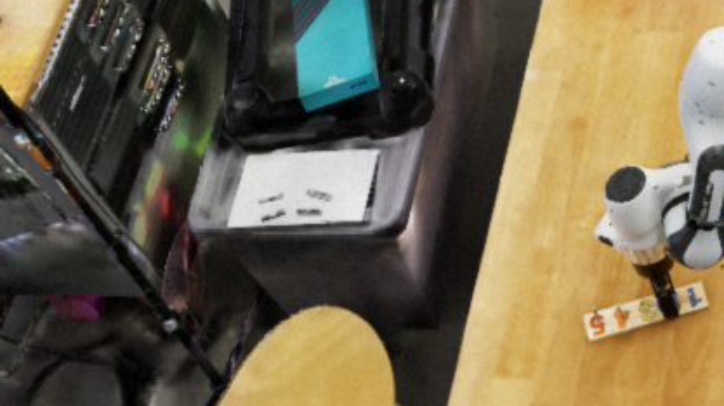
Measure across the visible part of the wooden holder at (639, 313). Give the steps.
Real span ≈ 13.1 cm
Opposite edges: (585, 327), (657, 307)
Span in pixels = √((657 − 585)² + (327 − 307)²) = 75 px
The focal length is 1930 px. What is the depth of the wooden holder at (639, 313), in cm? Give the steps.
Depth = focal length × real span / span in pixels = 1930 × 13.1 / 75 = 337.1 cm
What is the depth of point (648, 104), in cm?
362.6
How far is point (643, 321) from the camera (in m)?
3.33
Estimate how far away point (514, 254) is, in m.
3.49
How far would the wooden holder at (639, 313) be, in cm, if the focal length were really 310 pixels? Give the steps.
Depth = focal length × real span / span in pixels = 310 × 13.1 / 75 = 54.1 cm
